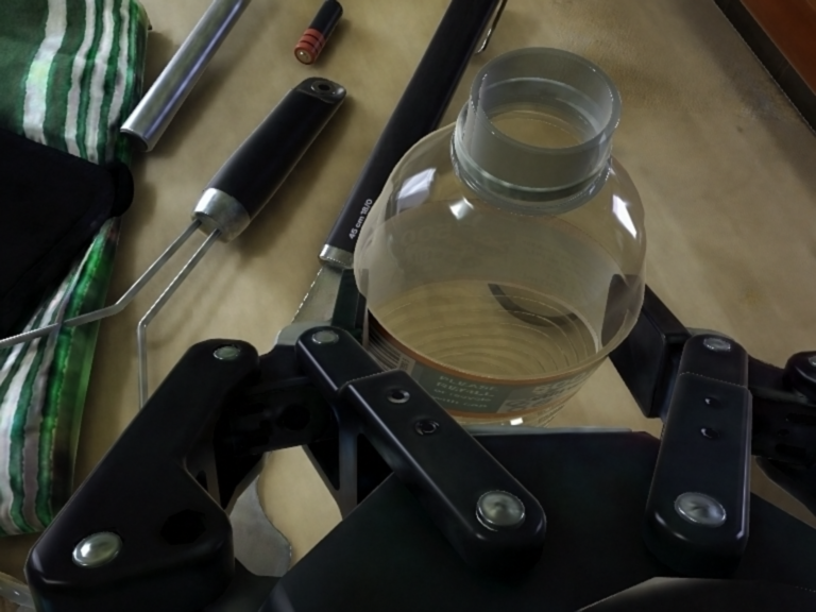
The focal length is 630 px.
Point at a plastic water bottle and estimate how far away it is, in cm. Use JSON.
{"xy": [516, 254], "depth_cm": 11.7}
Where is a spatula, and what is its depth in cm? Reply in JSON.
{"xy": [153, 115], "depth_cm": 35.7}
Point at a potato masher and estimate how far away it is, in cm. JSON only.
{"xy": [306, 119], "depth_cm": 35.5}
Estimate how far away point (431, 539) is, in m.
0.08
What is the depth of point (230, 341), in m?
0.12
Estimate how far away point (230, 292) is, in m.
0.33
